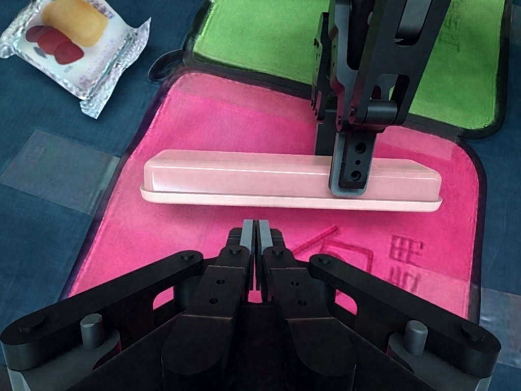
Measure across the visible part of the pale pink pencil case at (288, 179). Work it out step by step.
Real span ≈ 18.8 cm
Edges: (144, 175), (440, 185)
Apparent span = √((440 - 144)² + (185 - 175)²) = 296 px
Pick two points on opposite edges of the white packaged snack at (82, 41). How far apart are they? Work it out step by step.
Real span ≈ 9.7 cm
Edges: (27, 4), (124, 69)
Apparent span = √((124 - 27)² + (69 - 4)²) = 117 px
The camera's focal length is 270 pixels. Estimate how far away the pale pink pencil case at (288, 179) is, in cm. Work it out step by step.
Distance from the camera = focal length × real span / apparent span = 270 × 18.8 / 296 = 17.1 cm
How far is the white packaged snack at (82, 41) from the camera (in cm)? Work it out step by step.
Distance from the camera = focal length × real span / apparent span = 270 × 9.7 / 117 = 22.4 cm
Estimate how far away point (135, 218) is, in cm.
21.6
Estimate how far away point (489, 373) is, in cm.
6.7
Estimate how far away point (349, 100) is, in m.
0.145
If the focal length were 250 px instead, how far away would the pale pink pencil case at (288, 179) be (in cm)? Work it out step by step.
Distance from the camera = focal length × real span / apparent span = 250 × 18.8 / 296 = 15.9 cm
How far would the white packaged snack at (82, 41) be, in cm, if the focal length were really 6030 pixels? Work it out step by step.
Distance from the camera = focal length × real span / apparent span = 6030 × 9.7 / 117 = 499.9 cm
